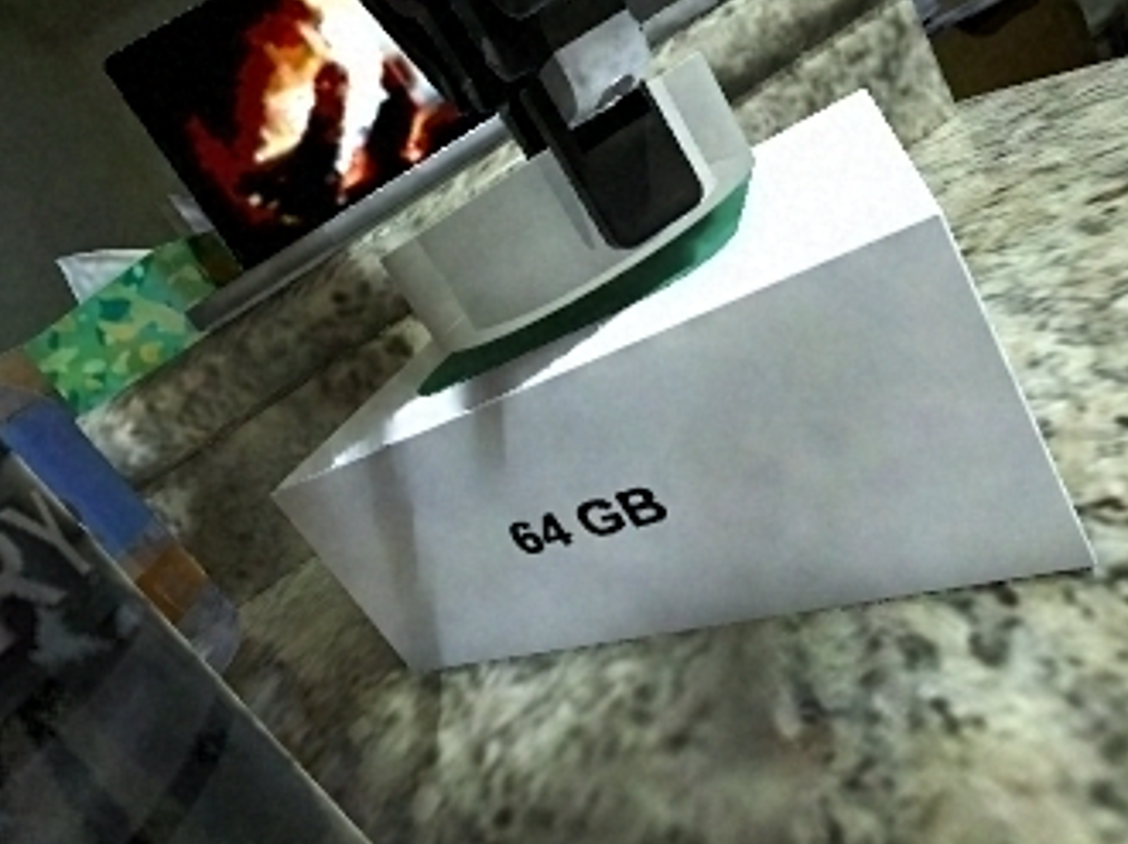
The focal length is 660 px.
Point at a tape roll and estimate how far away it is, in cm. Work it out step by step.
Location: (514, 281)
Endpoints: (538, 154), (617, 276)
Apparent span = sqrt((617 - 538)**2 + (276 - 154)**2) = 145 px
Actual span ~ 3.0 cm
Depth = focal length * actual span / apparent span = 660 * 3.0 / 145 = 13.7 cm
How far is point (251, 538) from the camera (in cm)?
32.3
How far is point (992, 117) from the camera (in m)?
0.331
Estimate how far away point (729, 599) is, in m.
0.137
